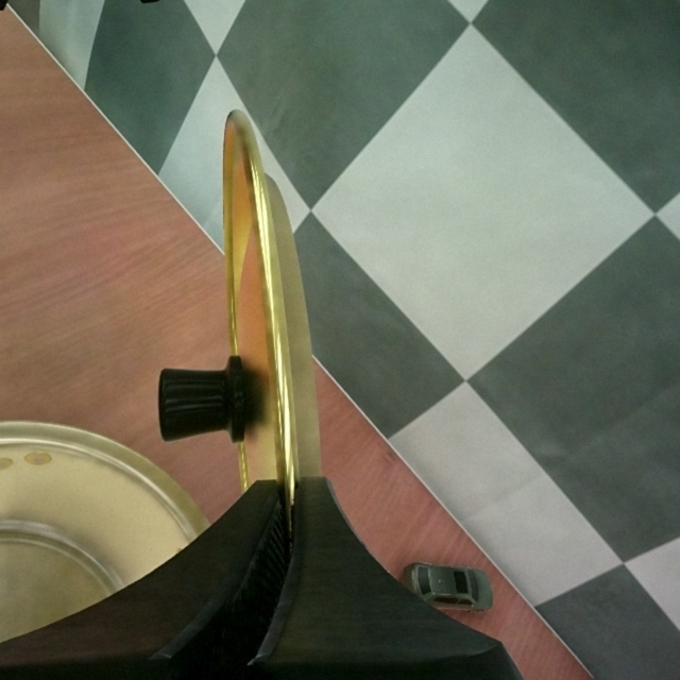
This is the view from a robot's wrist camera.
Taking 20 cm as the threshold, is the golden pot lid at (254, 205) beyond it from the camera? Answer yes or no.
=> no
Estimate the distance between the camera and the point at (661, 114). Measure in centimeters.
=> 31.9 cm, roughly.
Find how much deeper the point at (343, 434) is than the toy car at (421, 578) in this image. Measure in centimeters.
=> 5.8 cm behind.
